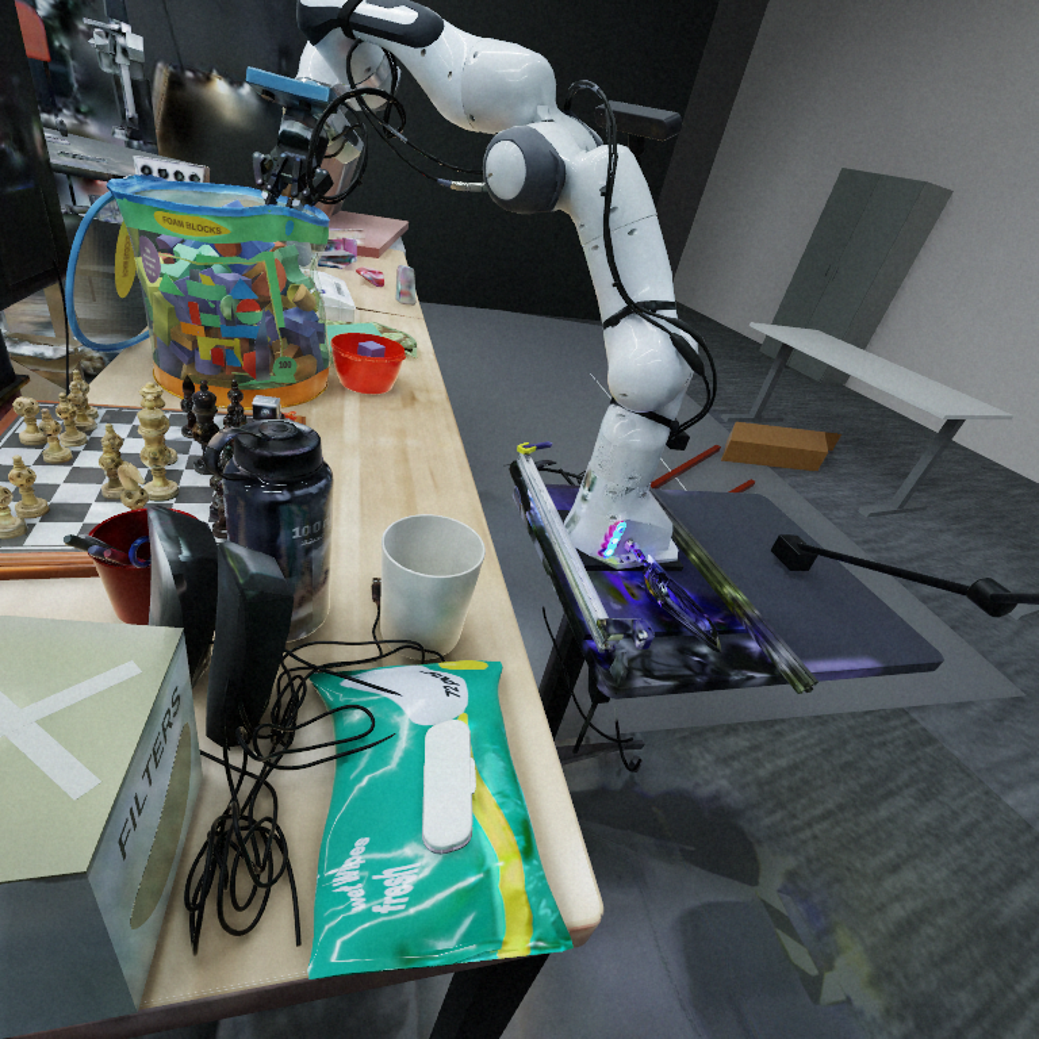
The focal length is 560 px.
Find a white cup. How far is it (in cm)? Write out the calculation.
Pixel: (430, 593)
Edge pixels: (381, 569), (473, 593)
Size in pixels = √((473 - 381)² + (593 - 569)²) = 95 px
True size ≈ 9.0 cm
Distance = focal length × true size / size in pixels = 560 × 9.0 / 95 = 53.1 cm
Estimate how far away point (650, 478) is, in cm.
92.6
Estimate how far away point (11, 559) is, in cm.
54.3
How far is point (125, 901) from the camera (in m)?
0.286
